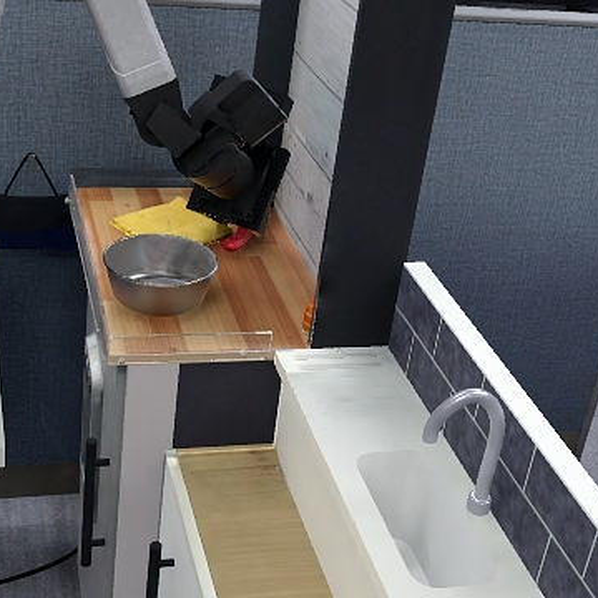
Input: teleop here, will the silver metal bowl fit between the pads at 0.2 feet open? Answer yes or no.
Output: no
